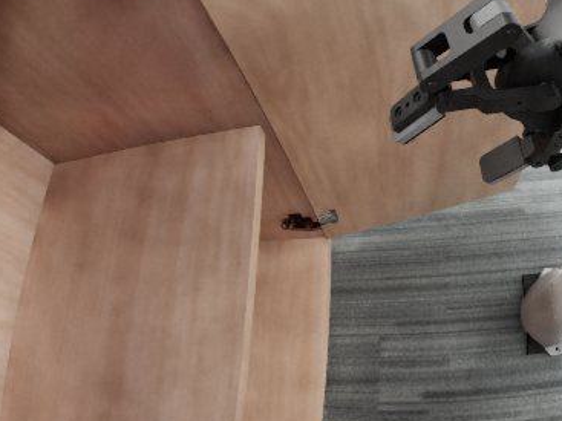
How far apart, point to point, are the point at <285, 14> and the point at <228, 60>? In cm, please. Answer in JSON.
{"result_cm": 8.3}

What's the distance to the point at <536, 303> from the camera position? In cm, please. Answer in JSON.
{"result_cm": 67.2}

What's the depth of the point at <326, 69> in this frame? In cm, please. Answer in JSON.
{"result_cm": 43.4}

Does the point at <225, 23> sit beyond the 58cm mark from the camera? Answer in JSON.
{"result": false}

